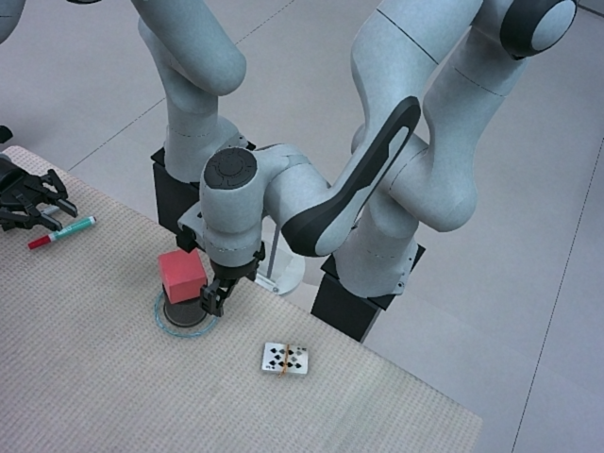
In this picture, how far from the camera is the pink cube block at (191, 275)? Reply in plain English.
The depth is 0.962 metres.
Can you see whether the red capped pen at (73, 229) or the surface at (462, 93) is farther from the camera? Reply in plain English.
That's the red capped pen at (73, 229).
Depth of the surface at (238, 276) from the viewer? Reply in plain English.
0.854 metres, roughly.
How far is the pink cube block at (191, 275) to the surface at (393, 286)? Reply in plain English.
Roughly 0.447 metres in a straight line.
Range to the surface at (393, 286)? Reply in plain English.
I'd say 1.169 metres.
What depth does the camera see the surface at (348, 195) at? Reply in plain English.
It's about 0.705 metres away.
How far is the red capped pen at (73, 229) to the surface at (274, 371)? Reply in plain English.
Just about 0.526 metres.
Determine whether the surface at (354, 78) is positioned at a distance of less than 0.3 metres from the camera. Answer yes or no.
No
